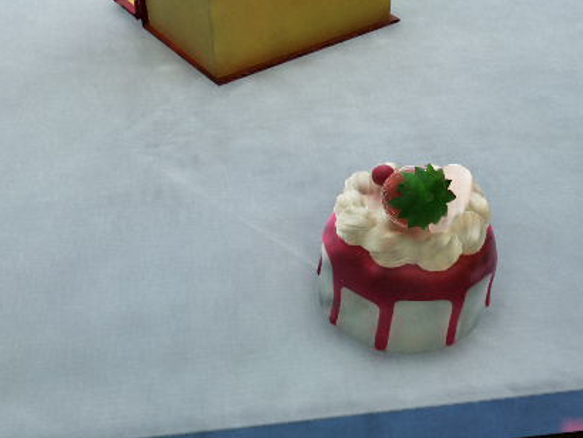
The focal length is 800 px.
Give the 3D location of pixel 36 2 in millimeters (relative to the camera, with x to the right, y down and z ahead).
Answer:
(-182, -155, 560)

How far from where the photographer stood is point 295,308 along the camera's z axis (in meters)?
0.321

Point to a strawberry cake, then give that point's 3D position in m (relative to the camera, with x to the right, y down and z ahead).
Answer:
(418, 221), at (0.043, 0.001, 0.273)

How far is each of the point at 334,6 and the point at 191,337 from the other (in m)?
0.256

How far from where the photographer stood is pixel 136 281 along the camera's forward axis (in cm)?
33.5

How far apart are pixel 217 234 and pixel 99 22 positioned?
0.244 m

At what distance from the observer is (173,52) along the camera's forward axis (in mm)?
495

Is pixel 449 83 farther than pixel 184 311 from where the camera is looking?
Yes

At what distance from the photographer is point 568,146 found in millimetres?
404

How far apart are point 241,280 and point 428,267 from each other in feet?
0.291

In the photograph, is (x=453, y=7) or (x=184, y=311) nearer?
(x=184, y=311)

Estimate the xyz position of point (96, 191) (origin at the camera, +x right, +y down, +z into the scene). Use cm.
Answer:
(-9.5, -1.3, 38.4)

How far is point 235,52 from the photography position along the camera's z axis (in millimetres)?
460

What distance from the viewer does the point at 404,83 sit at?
45.7cm

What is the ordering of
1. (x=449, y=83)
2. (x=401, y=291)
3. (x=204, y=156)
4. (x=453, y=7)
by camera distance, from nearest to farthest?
(x=401, y=291) → (x=204, y=156) → (x=449, y=83) → (x=453, y=7)

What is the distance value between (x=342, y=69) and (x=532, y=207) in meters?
0.156

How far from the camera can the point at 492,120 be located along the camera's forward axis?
1.392ft

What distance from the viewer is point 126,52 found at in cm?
49.7
